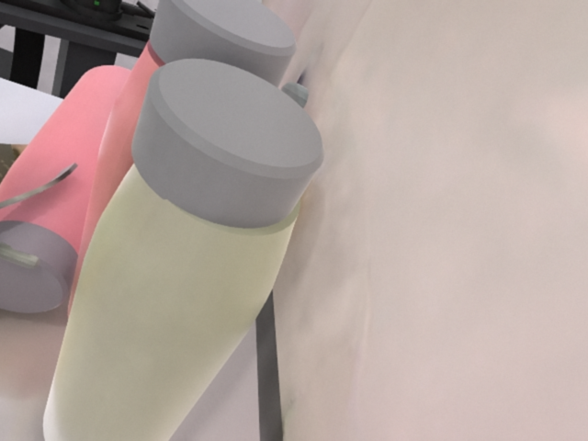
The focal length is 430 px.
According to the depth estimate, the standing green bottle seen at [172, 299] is 11.7 cm from the camera.
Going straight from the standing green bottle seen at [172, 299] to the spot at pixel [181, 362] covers 2.8 cm.
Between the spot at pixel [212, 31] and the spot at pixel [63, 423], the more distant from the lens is the spot at pixel [63, 423].
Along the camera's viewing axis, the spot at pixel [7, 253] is 20.6 cm out.
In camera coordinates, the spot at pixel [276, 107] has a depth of 12.2 cm.
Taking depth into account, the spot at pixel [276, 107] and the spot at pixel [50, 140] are 20.0 cm apart.
